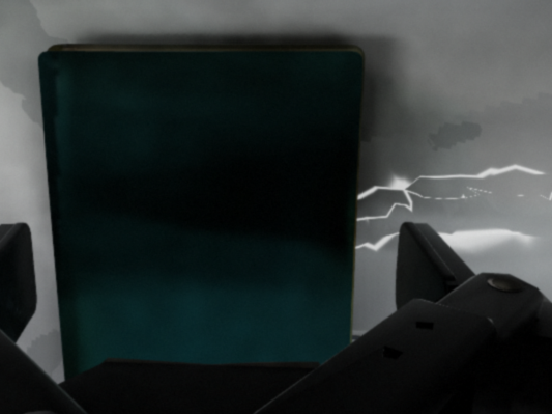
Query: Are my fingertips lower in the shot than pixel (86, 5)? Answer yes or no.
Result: yes
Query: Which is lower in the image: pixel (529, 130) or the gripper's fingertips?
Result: the gripper's fingertips
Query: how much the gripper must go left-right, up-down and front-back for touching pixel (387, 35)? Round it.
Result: right by 0.04 metres, then up by 0.05 metres, then forward by 0.01 metres
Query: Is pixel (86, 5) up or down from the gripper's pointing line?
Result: up
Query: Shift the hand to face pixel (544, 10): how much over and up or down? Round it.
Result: right by 0.08 metres, then up by 0.06 metres
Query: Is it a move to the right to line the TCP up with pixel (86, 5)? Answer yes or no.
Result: no
